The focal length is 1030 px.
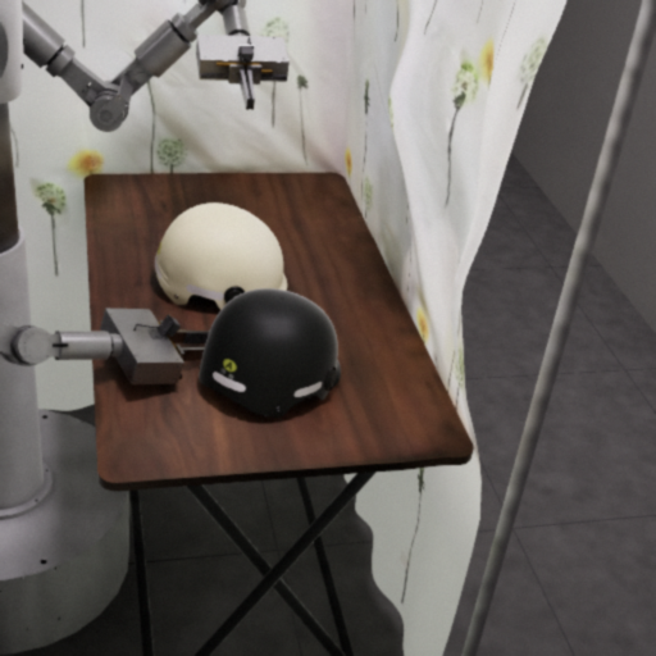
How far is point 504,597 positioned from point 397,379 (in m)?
0.841

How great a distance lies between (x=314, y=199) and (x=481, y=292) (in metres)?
1.281

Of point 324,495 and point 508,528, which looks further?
point 324,495

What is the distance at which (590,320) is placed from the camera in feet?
11.130

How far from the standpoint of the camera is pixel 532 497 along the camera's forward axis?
2671mm

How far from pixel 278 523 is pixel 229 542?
135 mm

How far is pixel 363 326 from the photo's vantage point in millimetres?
1930

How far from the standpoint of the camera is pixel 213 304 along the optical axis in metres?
1.939

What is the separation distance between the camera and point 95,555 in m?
2.051

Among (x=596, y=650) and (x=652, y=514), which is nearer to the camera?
(x=596, y=650)

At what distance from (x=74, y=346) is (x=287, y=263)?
0.571 m

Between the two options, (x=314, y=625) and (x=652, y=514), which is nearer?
(x=314, y=625)

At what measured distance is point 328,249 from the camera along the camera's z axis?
214.9 cm

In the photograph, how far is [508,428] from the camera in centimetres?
289.2

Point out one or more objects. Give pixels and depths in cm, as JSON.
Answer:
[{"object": "cream helmet", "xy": [232, 254], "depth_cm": 187.2}, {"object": "black helmet", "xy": [274, 363], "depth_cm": 163.5}]

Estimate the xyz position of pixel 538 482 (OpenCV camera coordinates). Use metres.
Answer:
(0.559, 0.410, 2.722)

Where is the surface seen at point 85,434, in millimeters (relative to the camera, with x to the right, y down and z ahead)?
(-542, 239, 2288)

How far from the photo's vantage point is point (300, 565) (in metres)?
2.403
